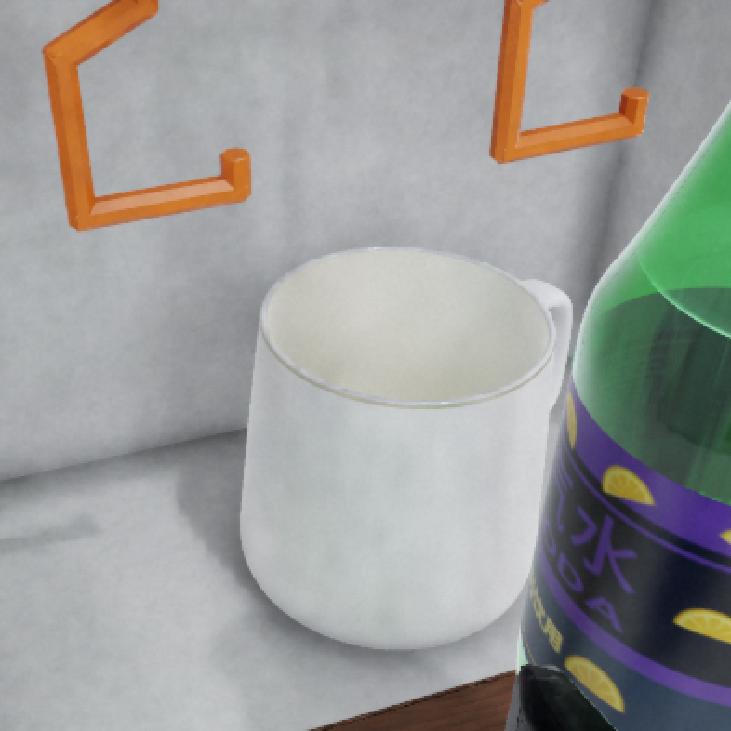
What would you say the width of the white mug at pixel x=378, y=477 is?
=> 0.084 meters
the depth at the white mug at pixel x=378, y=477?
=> 0.294 meters
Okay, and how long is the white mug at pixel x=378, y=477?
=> 0.123 meters
